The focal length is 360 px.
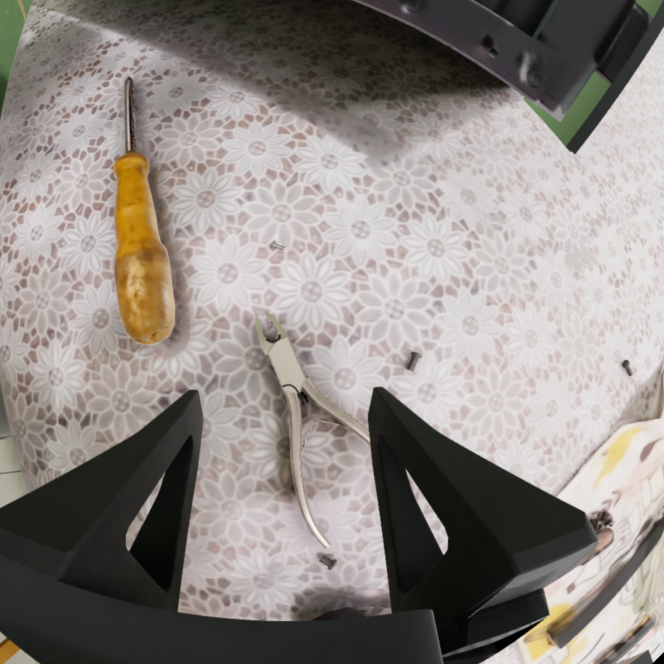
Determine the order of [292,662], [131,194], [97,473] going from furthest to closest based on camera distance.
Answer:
[131,194] → [97,473] → [292,662]

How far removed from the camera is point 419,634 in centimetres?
3.5

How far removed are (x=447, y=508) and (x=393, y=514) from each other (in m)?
0.037

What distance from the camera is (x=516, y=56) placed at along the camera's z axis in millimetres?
62

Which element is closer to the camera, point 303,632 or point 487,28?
point 303,632

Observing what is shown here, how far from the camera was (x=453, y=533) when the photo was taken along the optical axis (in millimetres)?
57

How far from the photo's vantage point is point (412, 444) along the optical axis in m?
0.079

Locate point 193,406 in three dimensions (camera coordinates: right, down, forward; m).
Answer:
(-0.041, 0.023, 0.102)

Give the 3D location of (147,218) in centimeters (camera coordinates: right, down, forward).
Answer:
(-7.9, -4.7, 13.5)

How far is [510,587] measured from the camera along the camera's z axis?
0.140 ft

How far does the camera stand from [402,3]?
6.3 cm

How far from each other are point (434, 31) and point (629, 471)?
0.844 ft

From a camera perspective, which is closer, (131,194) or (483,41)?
(483,41)

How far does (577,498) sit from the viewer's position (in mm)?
162

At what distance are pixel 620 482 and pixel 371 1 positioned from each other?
0.272 m

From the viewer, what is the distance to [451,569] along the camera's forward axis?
0.184 feet

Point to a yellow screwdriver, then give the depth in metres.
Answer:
(154,313), 0.127 metres

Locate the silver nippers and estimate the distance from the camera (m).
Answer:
(294, 385), 0.147 m

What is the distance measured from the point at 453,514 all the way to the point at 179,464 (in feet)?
0.251
